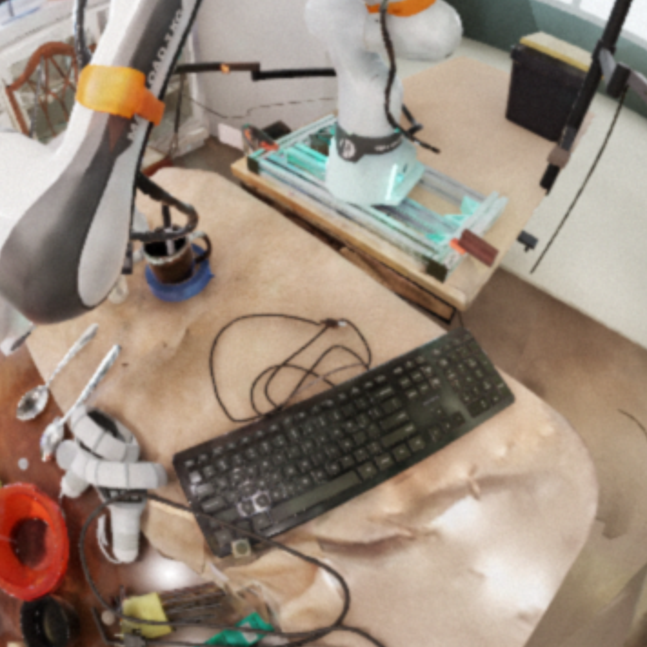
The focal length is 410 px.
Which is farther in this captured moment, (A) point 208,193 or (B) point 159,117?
(A) point 208,193

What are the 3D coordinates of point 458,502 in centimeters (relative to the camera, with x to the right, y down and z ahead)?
(15.4, 21.3, 43.5)

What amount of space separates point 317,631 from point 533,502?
12.04 inches

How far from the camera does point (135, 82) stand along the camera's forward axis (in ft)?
0.577

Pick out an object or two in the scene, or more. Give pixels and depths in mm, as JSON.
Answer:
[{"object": "red bowl", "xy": [35, 520], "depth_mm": 421}, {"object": "chair", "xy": [69, 51], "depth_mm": 1191}, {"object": "black keyboard", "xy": [284, 446], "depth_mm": 481}]

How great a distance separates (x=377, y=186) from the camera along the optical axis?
71.9cm

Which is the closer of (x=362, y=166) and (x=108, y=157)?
(x=108, y=157)

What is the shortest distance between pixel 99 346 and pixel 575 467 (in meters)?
0.725

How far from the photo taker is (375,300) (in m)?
0.629

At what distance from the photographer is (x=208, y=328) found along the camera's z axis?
58.6cm

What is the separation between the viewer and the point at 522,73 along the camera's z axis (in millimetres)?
902

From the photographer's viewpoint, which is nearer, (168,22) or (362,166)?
(168,22)

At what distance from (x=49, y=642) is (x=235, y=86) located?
2292mm

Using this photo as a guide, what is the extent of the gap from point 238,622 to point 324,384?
328 millimetres

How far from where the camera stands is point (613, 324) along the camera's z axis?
1.541 m

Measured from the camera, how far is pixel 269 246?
0.686 metres

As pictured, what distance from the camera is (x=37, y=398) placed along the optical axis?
1.722 feet

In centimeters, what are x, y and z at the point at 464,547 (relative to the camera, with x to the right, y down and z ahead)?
(15.8, 26.7, 41.5)
